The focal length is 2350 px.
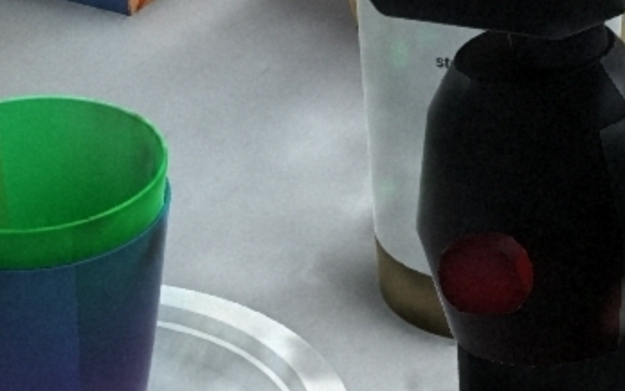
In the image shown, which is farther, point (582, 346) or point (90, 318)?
point (90, 318)

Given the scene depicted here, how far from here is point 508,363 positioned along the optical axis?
308 mm

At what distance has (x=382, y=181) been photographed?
0.746 m

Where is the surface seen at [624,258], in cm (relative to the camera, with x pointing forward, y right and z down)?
(29.7, 3.9, 0.8)

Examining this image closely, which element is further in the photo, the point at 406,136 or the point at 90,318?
the point at 406,136

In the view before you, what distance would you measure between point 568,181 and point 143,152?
1.326ft

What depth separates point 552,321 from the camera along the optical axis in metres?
0.301

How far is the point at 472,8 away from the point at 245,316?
18.19 inches

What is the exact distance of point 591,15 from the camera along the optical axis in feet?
0.917

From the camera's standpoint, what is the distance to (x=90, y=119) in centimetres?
69.9

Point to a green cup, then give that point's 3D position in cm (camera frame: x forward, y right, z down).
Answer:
(114,181), at (70.3, -5.9, -0.4)

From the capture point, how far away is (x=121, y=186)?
701 mm

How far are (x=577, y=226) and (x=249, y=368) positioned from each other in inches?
17.34

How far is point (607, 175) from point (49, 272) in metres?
0.364

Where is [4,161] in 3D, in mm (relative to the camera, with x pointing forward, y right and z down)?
(705, -92, -10)

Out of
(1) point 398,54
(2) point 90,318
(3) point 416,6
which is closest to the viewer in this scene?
(3) point 416,6

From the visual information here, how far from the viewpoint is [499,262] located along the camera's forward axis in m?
0.293

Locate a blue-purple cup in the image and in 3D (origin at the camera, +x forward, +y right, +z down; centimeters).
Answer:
[35, 390], at (66.8, -7.9, 5.5)

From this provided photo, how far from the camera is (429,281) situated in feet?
2.456
